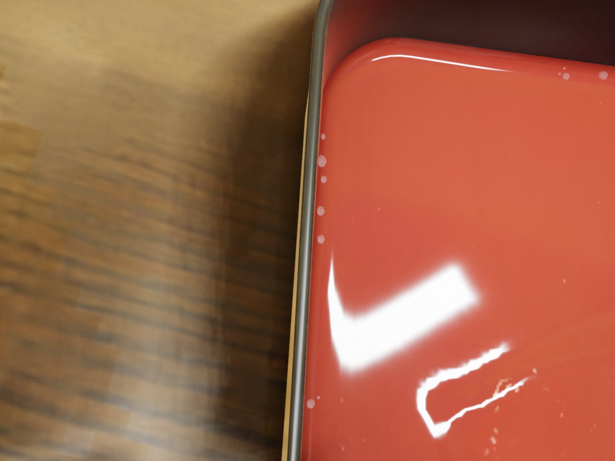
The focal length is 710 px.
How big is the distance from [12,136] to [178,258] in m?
0.04

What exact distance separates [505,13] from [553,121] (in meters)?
0.03

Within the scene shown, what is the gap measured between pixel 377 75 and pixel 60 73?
0.06m

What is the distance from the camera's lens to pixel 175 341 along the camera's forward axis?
0.435 ft

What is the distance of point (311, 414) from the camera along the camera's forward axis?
0.413ft

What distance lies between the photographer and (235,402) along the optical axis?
13.3 cm

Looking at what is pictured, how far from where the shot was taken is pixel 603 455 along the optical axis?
5.26 inches

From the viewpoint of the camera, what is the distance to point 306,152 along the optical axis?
0.311 ft

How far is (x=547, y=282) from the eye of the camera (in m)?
0.14

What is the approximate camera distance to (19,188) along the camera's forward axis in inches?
5.15

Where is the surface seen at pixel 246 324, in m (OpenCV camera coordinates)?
(-0.012, 0.018, 0.135)

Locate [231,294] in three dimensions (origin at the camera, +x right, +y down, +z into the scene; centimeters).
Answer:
(-1.4, 1.2, 13.5)

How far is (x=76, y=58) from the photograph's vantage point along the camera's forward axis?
13.6 centimetres

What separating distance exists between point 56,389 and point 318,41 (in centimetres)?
7.8

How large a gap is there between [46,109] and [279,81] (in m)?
0.04

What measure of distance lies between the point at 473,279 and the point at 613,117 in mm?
45

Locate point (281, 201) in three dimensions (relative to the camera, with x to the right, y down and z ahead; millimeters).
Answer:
(-5, -6, 139)

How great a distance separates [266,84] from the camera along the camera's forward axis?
0.14 metres
